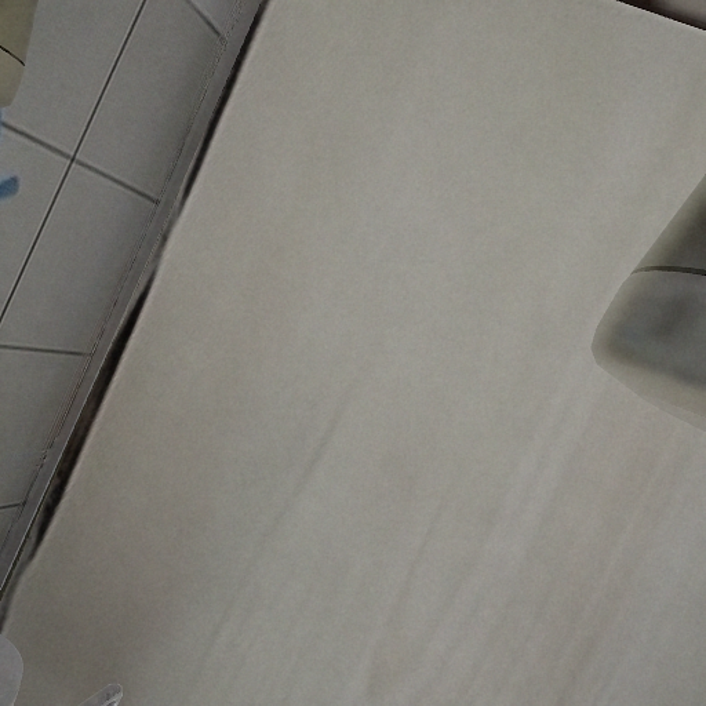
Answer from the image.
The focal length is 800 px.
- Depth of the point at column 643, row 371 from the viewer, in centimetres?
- The point at column 643, row 371 has a depth from the camera of 7.7 cm.
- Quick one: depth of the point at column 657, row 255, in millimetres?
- The camera sees the point at column 657, row 255 at a depth of 84 mm.
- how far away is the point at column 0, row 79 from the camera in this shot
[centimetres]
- The z-distance from the camera to the point at column 0, row 79 is 16.6 cm.
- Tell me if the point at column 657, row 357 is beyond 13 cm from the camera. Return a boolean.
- false
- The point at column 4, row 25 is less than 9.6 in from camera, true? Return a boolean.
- true
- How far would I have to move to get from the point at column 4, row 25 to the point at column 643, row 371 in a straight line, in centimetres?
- The real-world distance between the point at column 4, row 25 and the point at column 643, row 371 is approximately 14.8 cm.
